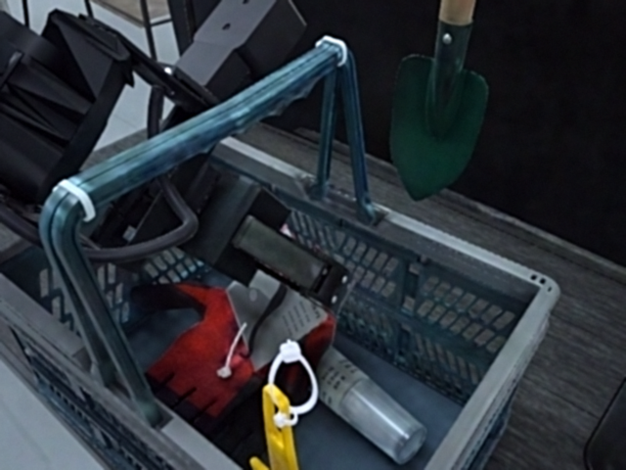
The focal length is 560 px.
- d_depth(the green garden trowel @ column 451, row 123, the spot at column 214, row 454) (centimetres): 11.8
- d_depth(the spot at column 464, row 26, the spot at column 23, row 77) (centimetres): 8.0
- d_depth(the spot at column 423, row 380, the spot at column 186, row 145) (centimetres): 19.6
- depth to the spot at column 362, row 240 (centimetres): 39.3
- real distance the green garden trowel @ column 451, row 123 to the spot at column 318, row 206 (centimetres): 10.7
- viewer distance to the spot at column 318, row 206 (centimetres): 40.3
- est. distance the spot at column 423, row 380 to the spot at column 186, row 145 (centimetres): 28.5
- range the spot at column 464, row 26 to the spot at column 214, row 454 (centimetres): 26.3
